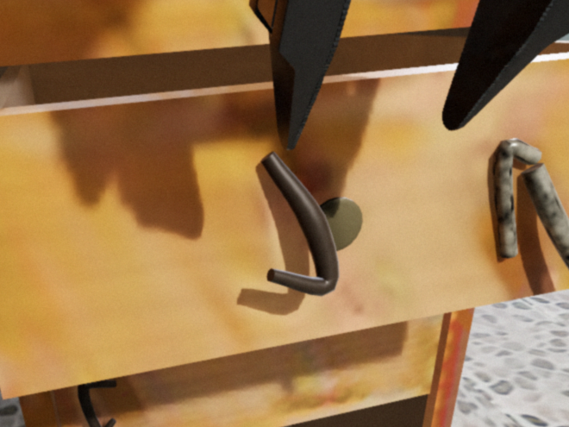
Question: Kindly provide the distance between the surface at (411, 268) and the surface at (277, 274). (Unit: inches) Return JSON.
Answer: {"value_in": 2.9}

Question: distance the surface at (25, 327) and the surface at (9, 259)
(Unit: inches) Return JSON.
Answer: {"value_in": 1.1}

Question: Given the surface at (277, 274) and the surface at (390, 195), return the one closer to the camera. Return JSON.
Answer: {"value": "surface at (277, 274)"}

Question: Is it the case that the surface at (411, 268) lies farther from the camera than the surface at (25, 327)? Return JSON.
Answer: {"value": true}

Question: does the surface at (12, 301) sit closer to the lens than the surface at (548, 157) does
Return JSON.
Answer: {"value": true}

Question: How far from the surface at (12, 301) is the surface at (390, 195)? (Unit: inches) Return JSON.
Answer: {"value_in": 5.8}

